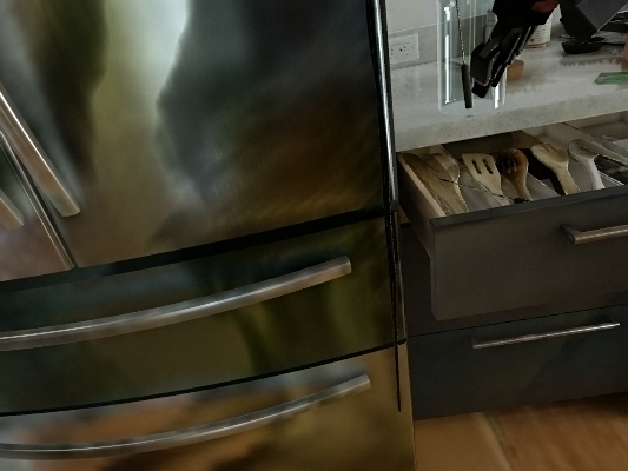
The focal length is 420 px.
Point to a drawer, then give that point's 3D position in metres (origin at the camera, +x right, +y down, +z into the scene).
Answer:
(526, 345), at (0.525, 0.273, 1.057)

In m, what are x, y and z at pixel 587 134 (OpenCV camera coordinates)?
(0.571, -0.211, 0.896)

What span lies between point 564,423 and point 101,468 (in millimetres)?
1169

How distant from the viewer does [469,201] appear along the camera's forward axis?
2.660 ft

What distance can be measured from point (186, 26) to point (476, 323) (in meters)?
0.886

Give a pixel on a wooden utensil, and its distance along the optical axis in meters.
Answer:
[493, 184], 0.785 meters

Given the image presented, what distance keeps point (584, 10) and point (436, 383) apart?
91.1cm

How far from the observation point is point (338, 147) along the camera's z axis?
0.536 metres

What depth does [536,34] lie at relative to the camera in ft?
3.902

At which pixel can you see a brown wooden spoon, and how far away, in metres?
(517,181), 0.764 metres

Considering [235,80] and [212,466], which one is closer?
[235,80]

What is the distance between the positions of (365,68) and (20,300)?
1.885 feet

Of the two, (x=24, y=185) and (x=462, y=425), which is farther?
(x=462, y=425)

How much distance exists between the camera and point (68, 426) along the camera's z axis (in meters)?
0.727

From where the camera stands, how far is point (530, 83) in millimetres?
887

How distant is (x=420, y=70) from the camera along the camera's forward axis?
47.81 inches

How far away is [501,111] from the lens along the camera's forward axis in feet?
2.473

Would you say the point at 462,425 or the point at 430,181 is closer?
the point at 430,181

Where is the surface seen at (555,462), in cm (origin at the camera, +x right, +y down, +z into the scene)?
(61.8, 58.1, 109.5)

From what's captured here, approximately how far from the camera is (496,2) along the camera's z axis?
51.9cm
